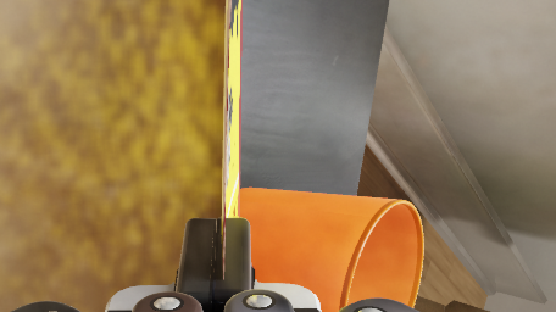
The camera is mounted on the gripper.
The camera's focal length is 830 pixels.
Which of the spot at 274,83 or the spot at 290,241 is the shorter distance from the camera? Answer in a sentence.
The spot at 290,241 is closest.
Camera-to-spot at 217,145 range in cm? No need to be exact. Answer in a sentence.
I'd say 25 cm.
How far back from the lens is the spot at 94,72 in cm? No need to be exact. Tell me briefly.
Looks like 22 cm.
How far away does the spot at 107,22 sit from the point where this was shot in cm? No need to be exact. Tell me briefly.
About 22 cm from the camera.
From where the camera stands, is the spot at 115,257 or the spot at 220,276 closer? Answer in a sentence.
The spot at 220,276 is closer to the camera.
